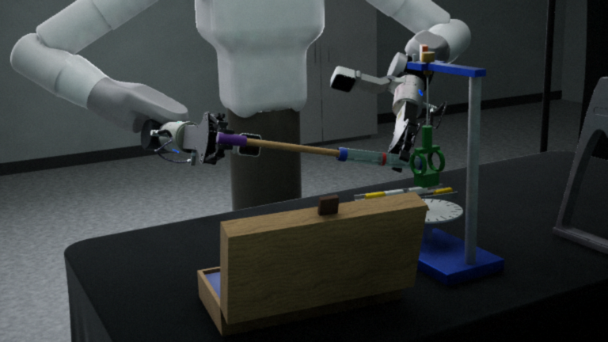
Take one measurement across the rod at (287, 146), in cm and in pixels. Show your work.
True span ~ 21.9 cm
Endpoints: (216, 137), (339, 153)
Span in pixels = sqrt((339 - 216)**2 + (153 - 137)**2) = 124 px
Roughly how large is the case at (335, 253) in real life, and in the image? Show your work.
True span ~ 30.9 cm
Endpoints: (197, 282), (422, 235)
Span in pixels = sqrt((422 - 197)**2 + (282 - 235)**2) = 230 px
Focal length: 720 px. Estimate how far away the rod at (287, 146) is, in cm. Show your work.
Distance from the camera = focal length * true span / span in pixels = 720 * 21.9 / 124 = 127.2 cm
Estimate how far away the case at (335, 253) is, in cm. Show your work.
Distance from the camera = focal length * true span / span in pixels = 720 * 30.9 / 230 = 96.7 cm
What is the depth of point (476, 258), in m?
1.070
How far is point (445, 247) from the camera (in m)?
1.117
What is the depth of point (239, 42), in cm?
150.8
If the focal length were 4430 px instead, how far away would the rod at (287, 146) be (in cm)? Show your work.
Distance from the camera = focal length * true span / span in pixels = 4430 * 21.9 / 124 = 782.4 cm
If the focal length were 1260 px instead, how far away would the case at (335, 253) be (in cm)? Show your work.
Distance from the camera = focal length * true span / span in pixels = 1260 * 30.9 / 230 = 169.3 cm
